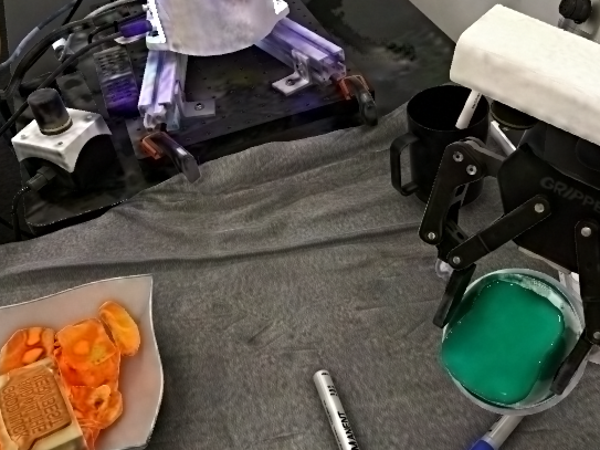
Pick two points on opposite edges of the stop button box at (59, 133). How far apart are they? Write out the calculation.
Real size ≈ 12.0 cm
Opposite edges: (44, 88), (80, 192)
Size in the image = √((80 − 44)² + (192 − 88)²) = 110 px
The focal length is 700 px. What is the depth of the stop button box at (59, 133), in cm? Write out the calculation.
Depth = focal length × real size / size in the image = 700 × 12.0 / 110 = 76.4 cm
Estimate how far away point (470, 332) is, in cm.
38.8
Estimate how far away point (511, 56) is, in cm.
25.8
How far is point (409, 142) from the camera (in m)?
0.685
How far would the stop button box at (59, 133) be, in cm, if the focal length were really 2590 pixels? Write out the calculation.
Depth = focal length × real size / size in the image = 2590 × 12.0 / 110 = 282.5 cm
